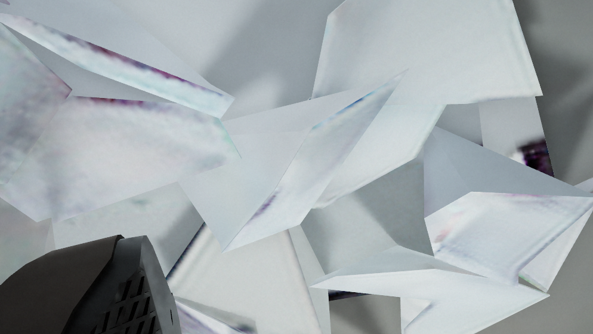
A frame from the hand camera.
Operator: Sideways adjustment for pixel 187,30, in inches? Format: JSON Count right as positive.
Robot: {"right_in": -1.7}
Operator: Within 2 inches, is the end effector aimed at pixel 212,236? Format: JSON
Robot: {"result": false}
